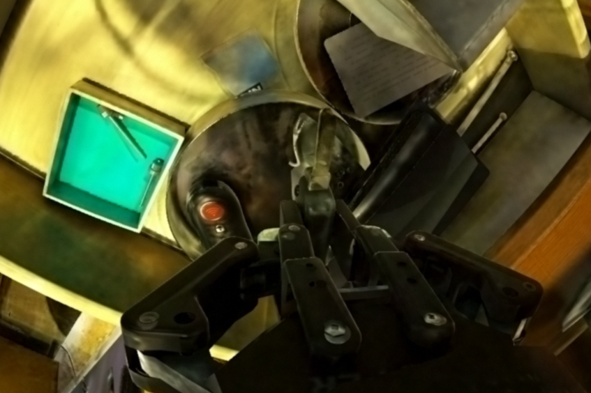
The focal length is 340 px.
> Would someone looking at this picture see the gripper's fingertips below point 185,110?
yes
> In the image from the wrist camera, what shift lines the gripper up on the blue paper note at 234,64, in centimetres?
left 4 / up 8
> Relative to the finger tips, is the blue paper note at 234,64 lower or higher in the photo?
higher
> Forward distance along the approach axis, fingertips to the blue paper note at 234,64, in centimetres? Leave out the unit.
3
